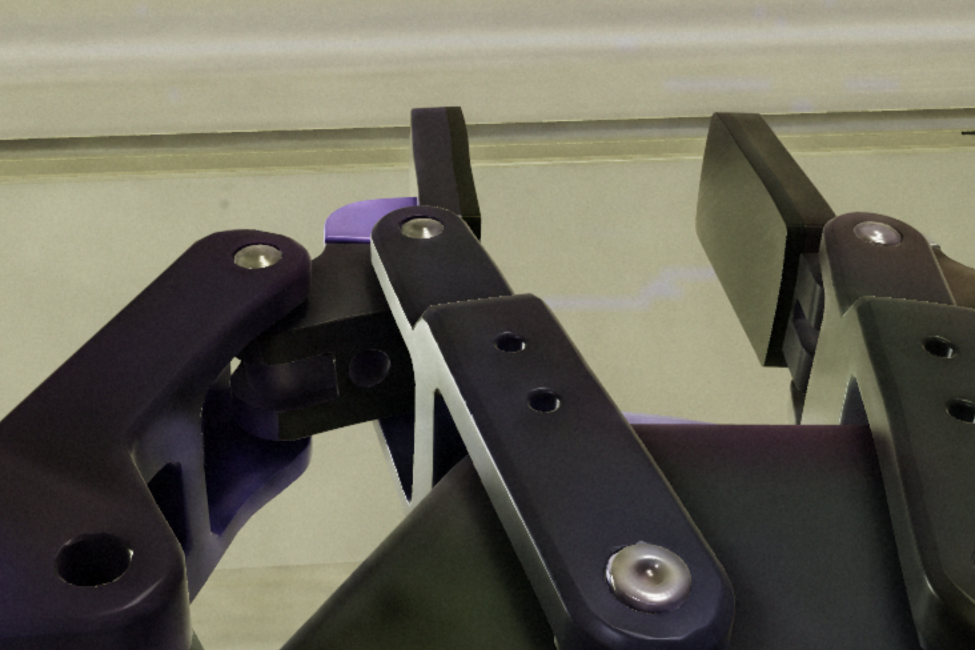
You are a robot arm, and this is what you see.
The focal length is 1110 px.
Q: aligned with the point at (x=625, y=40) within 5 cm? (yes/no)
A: yes
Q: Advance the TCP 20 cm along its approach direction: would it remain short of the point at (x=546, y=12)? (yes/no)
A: no
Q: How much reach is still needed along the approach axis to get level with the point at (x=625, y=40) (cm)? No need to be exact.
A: 10 cm.
